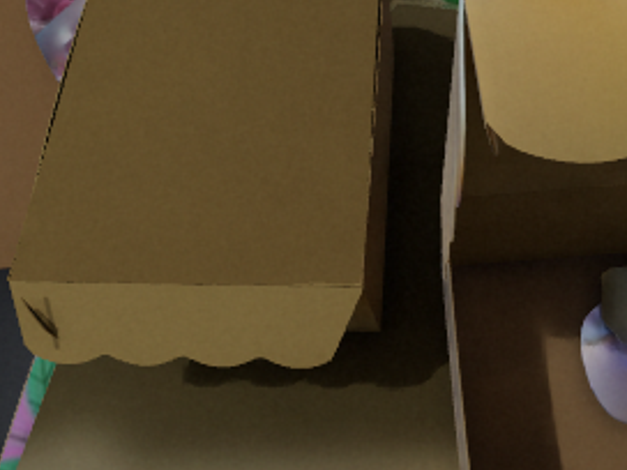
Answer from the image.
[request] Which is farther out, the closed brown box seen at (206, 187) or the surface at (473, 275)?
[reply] The surface at (473, 275)
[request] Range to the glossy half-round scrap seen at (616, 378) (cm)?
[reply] 21.6 cm
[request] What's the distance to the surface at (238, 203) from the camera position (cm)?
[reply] 20.3 cm
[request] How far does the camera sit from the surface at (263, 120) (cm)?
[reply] 21.3 cm
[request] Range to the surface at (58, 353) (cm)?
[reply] 21.3 cm
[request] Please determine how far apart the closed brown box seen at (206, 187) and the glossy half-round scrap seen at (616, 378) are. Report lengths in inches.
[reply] 6.7 in
